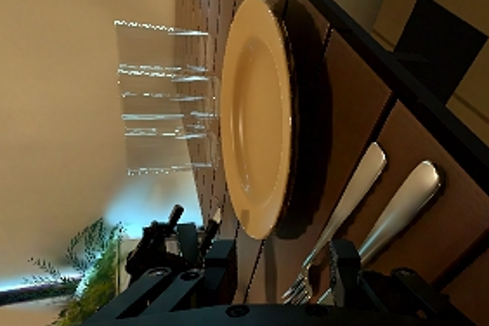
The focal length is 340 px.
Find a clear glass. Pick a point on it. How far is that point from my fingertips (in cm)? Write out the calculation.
Where the fingertips would meet: at (283, 267), depth: about 12.2 cm
Clear glass: at (136, 96), depth: about 49.3 cm
Forward = object depth - fingertip depth = 49.3 - 12.2 = 37.1 cm
Right of the fingertips: about -22.1 cm
Down from the fingertips: about -16.5 cm
Total distance = sqrt(forward^2 + right^2 + down^2) = sqrt(37.1^2 + (-22.1)^2 + (-16.5)^2) = 46.2 cm
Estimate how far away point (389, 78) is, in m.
0.198
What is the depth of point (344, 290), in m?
0.092
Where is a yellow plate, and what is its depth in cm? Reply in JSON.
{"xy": [252, 104], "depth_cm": 37.3}
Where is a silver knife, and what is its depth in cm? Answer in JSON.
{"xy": [392, 224], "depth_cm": 18.0}
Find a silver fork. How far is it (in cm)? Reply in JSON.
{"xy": [366, 172], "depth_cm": 19.9}
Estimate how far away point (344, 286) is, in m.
0.094
